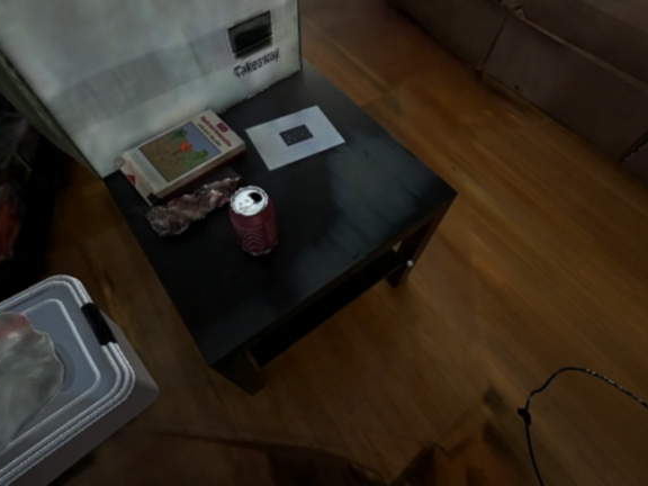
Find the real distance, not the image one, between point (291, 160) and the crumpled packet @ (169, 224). 27.1 centimeters
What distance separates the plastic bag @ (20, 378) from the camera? 59.8 centimeters
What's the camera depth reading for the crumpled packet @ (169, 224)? 59.7 centimeters
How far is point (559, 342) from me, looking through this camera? 100.8 centimeters
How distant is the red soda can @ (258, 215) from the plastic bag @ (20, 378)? 51.9 centimeters
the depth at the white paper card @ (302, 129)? 75.7 centimeters
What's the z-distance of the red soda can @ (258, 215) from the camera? 50.4 centimeters
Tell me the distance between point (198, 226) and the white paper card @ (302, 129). 31.2 centimeters
